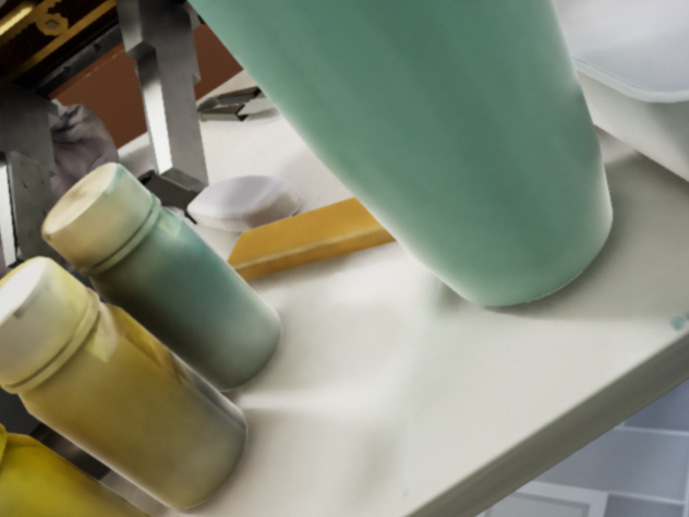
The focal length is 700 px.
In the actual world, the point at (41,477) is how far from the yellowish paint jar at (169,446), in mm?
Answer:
34 millimeters
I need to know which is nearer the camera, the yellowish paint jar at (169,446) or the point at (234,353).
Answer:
The yellowish paint jar at (169,446)
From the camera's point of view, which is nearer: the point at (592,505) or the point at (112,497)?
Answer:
The point at (112,497)
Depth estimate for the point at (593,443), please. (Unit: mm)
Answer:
964 millimeters
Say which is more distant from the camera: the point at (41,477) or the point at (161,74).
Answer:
The point at (161,74)
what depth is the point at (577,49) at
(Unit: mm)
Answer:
187 millimeters
